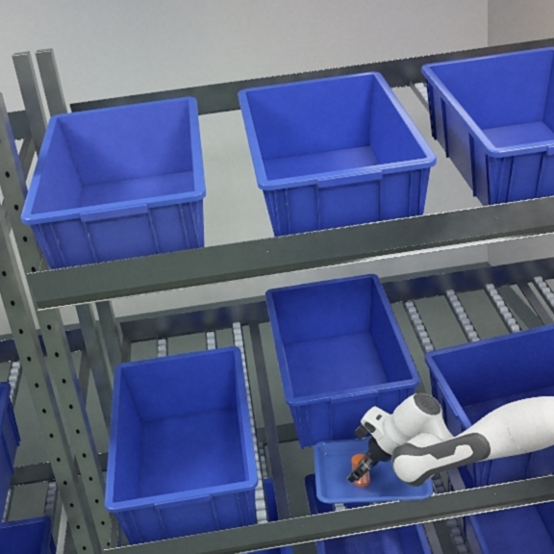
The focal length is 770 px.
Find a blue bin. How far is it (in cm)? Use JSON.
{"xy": [336, 344], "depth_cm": 255.9}
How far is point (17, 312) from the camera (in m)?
1.78
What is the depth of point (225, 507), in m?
1.91
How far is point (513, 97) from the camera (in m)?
2.05
